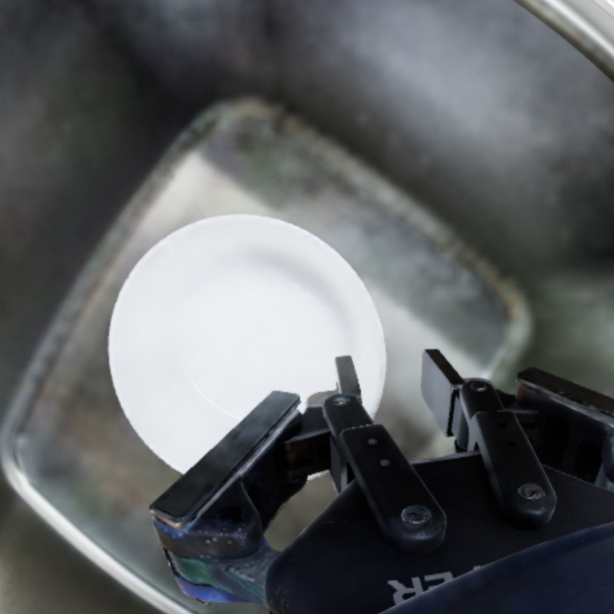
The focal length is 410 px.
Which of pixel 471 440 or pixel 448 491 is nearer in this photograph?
pixel 448 491

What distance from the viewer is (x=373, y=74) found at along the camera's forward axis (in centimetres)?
14.3

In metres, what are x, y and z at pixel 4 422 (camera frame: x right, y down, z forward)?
(-0.237, 0.094, 0.249)

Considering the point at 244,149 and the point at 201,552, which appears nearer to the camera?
the point at 201,552

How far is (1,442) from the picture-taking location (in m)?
0.254

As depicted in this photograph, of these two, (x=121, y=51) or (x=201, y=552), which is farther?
(x=121, y=51)

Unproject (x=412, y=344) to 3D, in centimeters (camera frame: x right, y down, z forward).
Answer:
(6.7, 2.4, 25.1)

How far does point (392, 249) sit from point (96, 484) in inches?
10.96

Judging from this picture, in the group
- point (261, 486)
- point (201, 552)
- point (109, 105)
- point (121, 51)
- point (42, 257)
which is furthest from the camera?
point (42, 257)

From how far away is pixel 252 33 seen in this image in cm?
16.4

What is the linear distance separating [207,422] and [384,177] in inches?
7.38

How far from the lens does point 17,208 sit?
15.6 cm

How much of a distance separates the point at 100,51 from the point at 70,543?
0.342 m

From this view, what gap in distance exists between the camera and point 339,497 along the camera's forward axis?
86mm

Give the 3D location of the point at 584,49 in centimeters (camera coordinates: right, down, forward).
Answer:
(6.7, -6.1, 6.8)

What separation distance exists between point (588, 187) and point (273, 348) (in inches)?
7.65

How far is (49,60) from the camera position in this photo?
118mm

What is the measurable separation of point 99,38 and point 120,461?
26.9 centimetres

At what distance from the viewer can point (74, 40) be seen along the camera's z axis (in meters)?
0.121

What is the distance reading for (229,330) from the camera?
252mm

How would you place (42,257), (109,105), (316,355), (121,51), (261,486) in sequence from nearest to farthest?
(261,486) → (121,51) → (109,105) → (42,257) → (316,355)

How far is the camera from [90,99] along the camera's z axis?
153 millimetres
